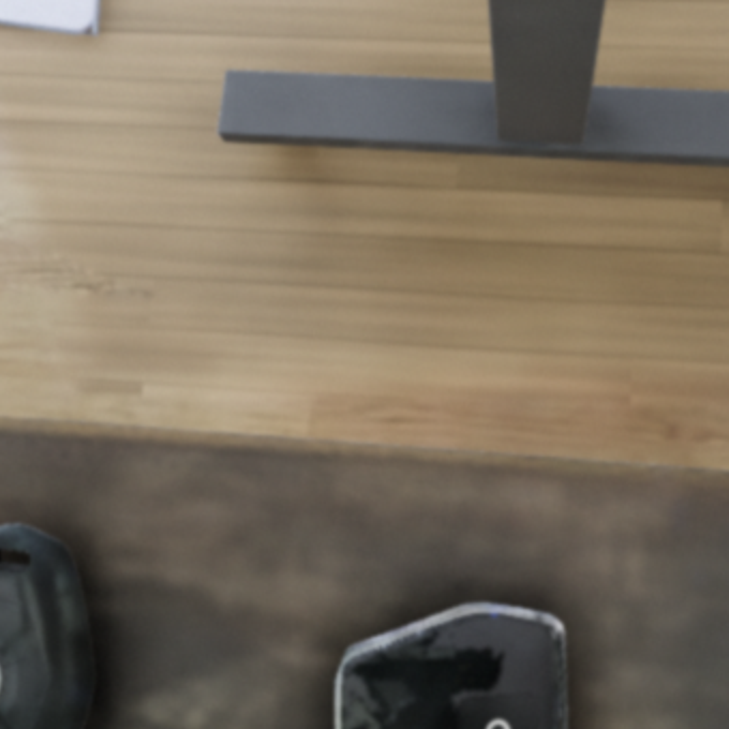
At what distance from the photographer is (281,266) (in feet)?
3.24

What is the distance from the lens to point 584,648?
0.16 meters

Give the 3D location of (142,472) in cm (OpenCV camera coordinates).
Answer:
(-4.0, 2.0, 17.8)

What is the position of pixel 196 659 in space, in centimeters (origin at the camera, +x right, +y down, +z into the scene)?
(-2.9, 5.2, 17.0)

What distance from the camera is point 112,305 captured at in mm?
1011

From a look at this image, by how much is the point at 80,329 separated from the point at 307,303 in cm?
24.4

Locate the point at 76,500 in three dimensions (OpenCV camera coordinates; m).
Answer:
(-0.053, 0.025, 0.179)

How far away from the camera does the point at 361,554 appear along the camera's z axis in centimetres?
16.8

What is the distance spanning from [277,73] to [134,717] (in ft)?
2.83

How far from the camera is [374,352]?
95.4 cm

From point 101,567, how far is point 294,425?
779mm

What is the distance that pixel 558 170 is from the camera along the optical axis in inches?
37.62

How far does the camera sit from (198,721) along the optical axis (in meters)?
0.17

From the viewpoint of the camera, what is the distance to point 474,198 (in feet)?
3.17

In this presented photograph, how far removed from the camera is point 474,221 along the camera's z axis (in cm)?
96.1
